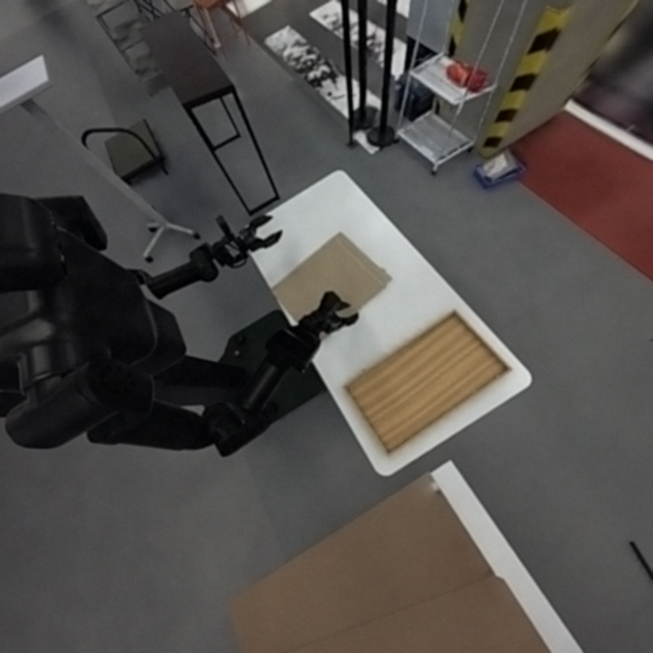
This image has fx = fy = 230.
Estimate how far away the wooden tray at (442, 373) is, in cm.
79.0
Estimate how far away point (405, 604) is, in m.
1.21
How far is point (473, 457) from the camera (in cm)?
135.6
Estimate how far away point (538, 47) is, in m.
1.35
